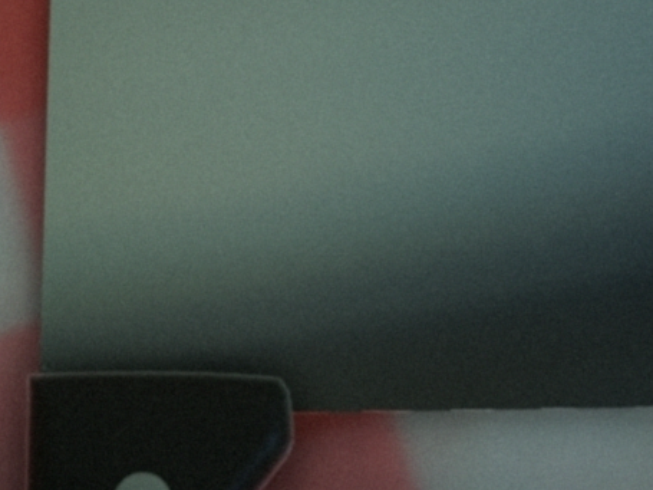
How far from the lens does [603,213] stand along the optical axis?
0.514 feet

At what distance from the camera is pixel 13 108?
15.9 cm

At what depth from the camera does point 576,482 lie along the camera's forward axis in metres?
0.158

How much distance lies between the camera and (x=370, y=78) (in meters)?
0.157

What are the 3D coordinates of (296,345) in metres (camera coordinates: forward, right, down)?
(0.149, -0.004, 0.012)

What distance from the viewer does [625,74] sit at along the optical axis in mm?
161

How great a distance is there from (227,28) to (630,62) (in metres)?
0.052

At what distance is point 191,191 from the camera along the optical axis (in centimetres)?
15.2

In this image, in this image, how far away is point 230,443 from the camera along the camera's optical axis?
0.140 m

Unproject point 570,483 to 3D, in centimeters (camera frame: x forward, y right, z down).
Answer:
(15.8, 3.1, 3.0)

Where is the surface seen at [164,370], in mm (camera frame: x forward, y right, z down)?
(147, -20, 15)

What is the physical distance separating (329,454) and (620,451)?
3.7 centimetres

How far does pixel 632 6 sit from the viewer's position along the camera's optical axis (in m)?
0.163

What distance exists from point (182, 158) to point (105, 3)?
0.91 inches

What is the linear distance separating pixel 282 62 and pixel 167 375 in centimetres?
4.3

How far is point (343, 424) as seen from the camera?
0.513 ft

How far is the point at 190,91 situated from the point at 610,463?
72 millimetres
